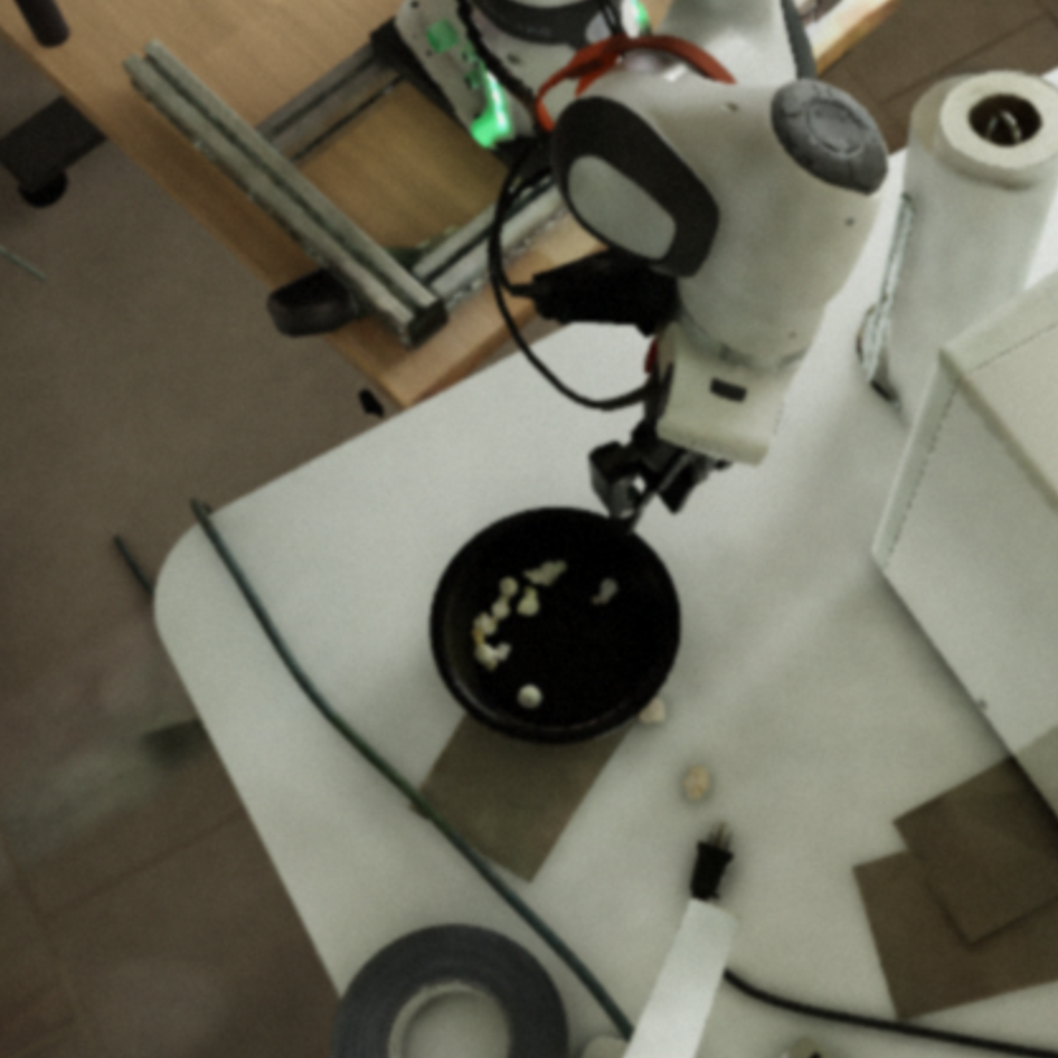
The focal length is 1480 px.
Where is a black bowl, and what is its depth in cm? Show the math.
Location: (559, 643)
Opposite edges: (428, 626), (679, 626)
Apparent span = 679 - 428 = 251 px
Physical span ~ 18.0 cm
Distance from the camera = focal length * physical span / apparent span = 1480 * 18.0 / 251 = 106.1 cm
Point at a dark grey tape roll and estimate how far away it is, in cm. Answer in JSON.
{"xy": [381, 1018], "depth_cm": 96.2}
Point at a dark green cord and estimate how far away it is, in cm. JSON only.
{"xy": [447, 828], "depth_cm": 102.1}
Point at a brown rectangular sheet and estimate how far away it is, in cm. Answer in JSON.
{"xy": [919, 945], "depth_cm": 102.1}
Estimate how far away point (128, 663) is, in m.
1.91
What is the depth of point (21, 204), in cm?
219.3
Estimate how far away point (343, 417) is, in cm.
204.3
